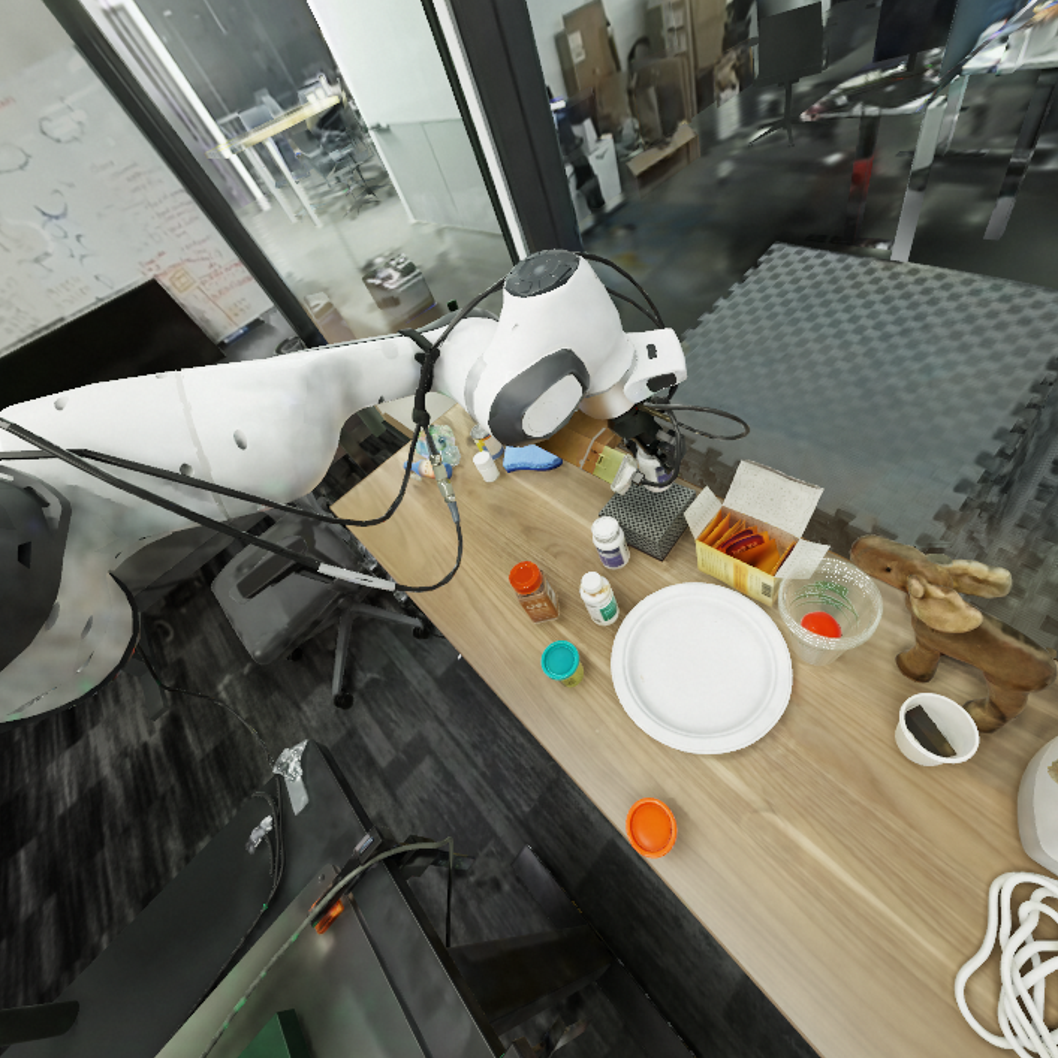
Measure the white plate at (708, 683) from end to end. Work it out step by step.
Real span ≈ 21.8 cm
Opposite edges: (610, 668), (791, 668)
Span in pixels = 791 - 610 = 181 px
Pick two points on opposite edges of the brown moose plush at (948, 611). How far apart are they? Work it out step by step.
Real span ≈ 19.2 cm
Opposite edges: (909, 544), (1012, 721)
Span in pixels = √((1012 - 909)² + (721 - 544)²) = 205 px
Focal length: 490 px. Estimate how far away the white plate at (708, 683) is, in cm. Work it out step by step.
Depth = focal length · real span / span in pixels = 490 · 21.8 / 181 = 59.0 cm
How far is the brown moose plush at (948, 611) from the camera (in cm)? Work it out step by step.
Depth = focal length · real span / span in pixels = 490 · 19.2 / 205 = 45.9 cm
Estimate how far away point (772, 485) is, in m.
0.65
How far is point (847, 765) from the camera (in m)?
0.53
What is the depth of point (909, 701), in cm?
49.4
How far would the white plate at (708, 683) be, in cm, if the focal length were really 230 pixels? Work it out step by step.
Depth = focal length · real span / span in pixels = 230 · 21.8 / 181 = 27.7 cm
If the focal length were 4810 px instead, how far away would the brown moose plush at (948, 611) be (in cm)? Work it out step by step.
Depth = focal length · real span / span in pixels = 4810 · 19.2 / 205 = 450.5 cm
